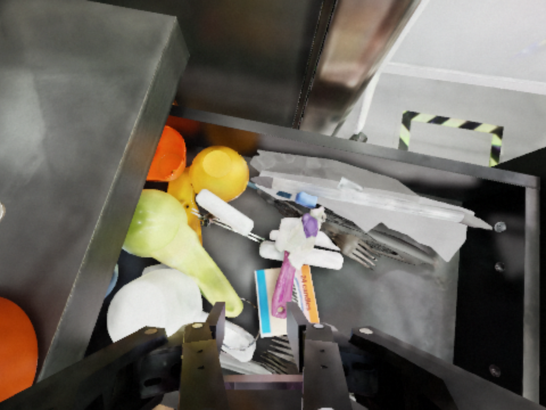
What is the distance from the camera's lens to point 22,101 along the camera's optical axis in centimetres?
16.0

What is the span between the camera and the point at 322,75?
0.726 feet

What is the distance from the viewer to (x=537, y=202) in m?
0.243

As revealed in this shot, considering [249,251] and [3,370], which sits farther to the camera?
[249,251]

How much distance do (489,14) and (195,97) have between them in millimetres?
901

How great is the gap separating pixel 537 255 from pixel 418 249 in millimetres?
89

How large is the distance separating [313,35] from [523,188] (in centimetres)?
24.9

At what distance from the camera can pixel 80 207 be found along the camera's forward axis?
0.479 feet

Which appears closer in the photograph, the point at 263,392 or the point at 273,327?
the point at 263,392

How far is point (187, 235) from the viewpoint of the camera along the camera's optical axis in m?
0.247

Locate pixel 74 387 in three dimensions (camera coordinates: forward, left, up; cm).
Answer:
(5.5, 5.4, -5.0)

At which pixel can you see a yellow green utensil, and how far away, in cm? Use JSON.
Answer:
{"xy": [175, 248], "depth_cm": 24.2}

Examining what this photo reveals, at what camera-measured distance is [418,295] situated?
0.932 feet

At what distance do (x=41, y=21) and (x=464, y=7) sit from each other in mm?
973

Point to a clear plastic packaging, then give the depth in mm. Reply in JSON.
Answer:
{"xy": [418, 208], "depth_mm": 259}

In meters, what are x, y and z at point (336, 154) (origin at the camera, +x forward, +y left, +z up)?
(0.252, -0.065, 0.055)

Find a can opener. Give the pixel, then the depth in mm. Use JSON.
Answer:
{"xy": [229, 213], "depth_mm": 244}

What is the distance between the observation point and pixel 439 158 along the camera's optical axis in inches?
9.65

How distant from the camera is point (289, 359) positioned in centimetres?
25.6

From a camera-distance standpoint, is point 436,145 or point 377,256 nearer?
point 377,256

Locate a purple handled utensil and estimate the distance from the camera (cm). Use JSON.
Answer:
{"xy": [300, 242], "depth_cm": 24.1}
